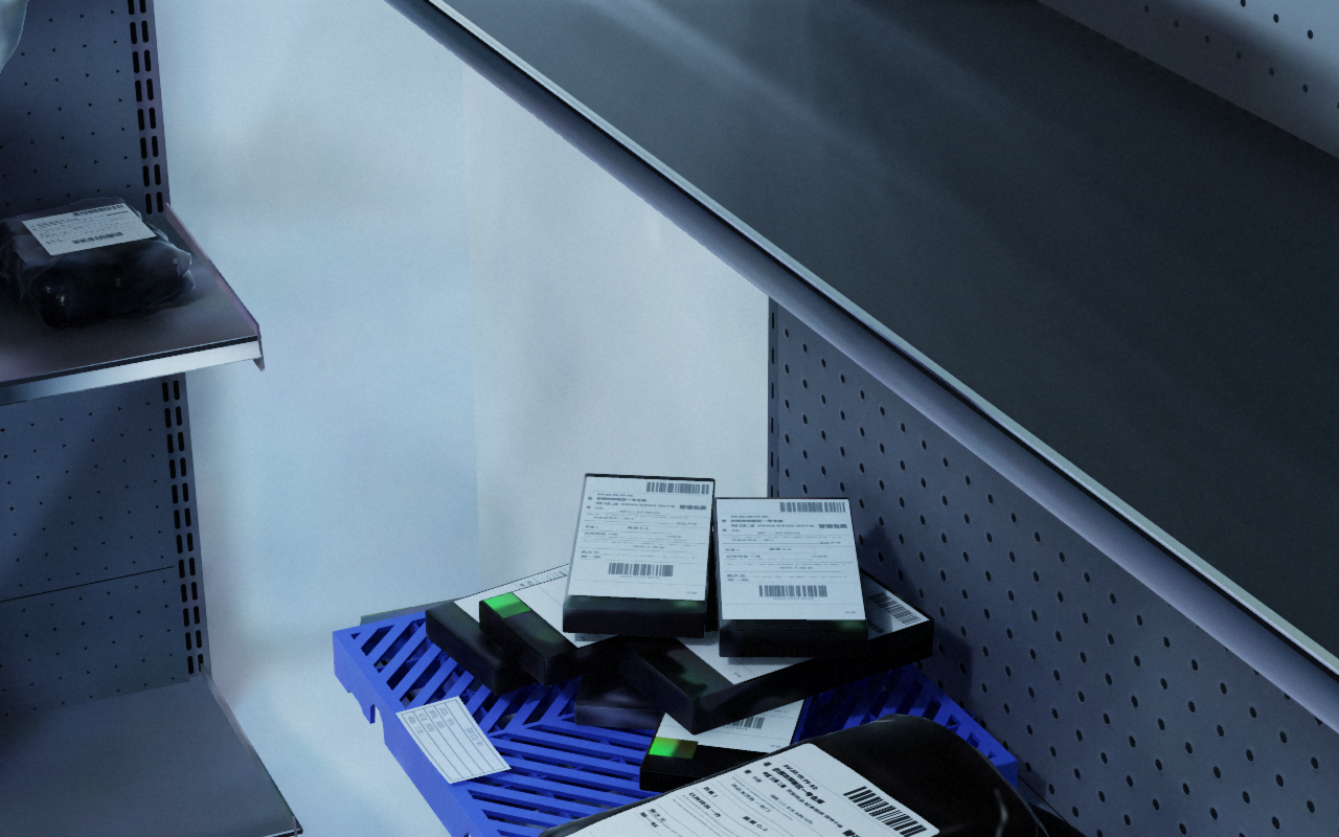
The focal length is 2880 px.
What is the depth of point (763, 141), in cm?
124.9
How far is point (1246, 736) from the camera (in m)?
1.431
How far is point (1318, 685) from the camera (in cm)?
83.6
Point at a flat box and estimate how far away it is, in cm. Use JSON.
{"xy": [616, 585], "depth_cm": 162.7}
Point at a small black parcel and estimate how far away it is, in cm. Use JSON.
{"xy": [115, 266], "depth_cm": 219.2}
